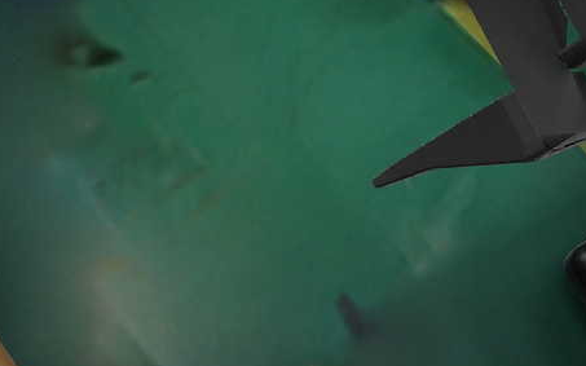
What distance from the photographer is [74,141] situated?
107.9cm

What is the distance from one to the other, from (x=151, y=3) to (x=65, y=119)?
0.701 ft

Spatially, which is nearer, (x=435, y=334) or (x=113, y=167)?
(x=435, y=334)

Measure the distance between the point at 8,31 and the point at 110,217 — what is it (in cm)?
32.5

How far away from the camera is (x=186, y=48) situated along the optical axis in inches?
44.19

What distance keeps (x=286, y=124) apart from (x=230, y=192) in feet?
0.41

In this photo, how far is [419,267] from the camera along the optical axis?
39.37 inches

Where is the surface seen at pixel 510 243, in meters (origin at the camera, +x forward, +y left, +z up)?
(1.006, -0.291, -0.081)

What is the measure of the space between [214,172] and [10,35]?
363 mm

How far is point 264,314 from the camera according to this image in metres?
0.99

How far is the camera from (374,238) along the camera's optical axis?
101.6cm

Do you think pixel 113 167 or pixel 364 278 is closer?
pixel 364 278

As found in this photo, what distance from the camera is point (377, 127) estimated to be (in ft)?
3.51

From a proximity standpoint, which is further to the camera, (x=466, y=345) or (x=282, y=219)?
(x=282, y=219)

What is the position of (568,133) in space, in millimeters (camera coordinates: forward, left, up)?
(202, -74, 13)

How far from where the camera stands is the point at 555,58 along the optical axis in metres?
0.20

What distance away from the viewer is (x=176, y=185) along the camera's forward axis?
105.2 cm

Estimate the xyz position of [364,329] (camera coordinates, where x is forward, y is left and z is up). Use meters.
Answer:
(0.975, -0.092, -0.188)

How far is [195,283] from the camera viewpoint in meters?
1.00

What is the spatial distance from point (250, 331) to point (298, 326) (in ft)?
0.20

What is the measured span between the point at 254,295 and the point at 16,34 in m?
0.52
